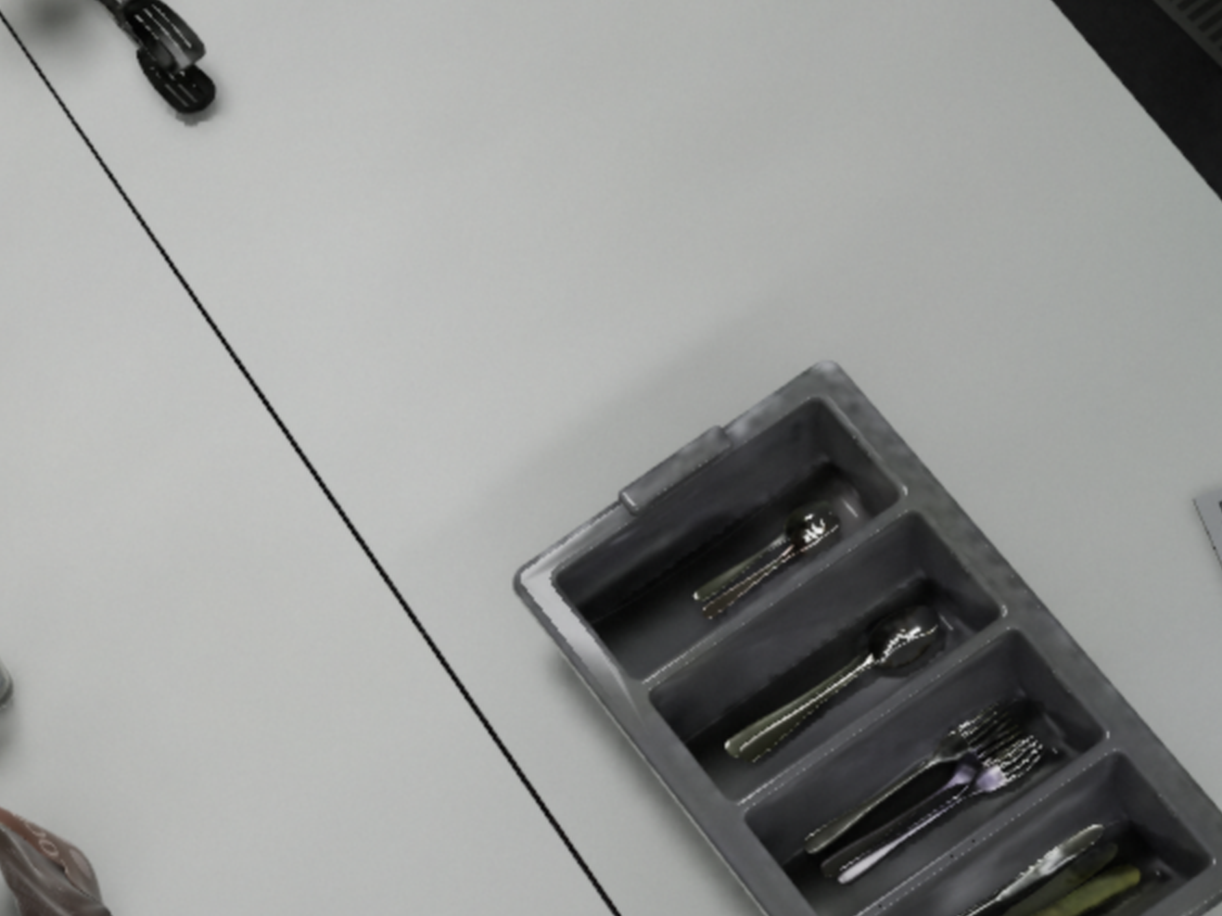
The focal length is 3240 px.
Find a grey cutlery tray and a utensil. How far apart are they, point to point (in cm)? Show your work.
Grey cutlery tray: pixel (726, 493), depth ≈ 263.7 cm
Utensil: pixel (1097, 888), depth ≈ 250.8 cm
Offset in the image plane ≈ 41.2 cm
Depth offset = 263.7 - 250.8 = 12.9 cm
Total distance = sqrt(offset in the image plane^2 + depth offset^2) = sqrt(41.2^2 + 12.9^2) = 43.2 cm
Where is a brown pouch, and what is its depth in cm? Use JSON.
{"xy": [46, 886], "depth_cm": 255.9}
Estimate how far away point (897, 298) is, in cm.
270.7
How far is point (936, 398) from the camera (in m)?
2.673
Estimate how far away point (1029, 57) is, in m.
2.756
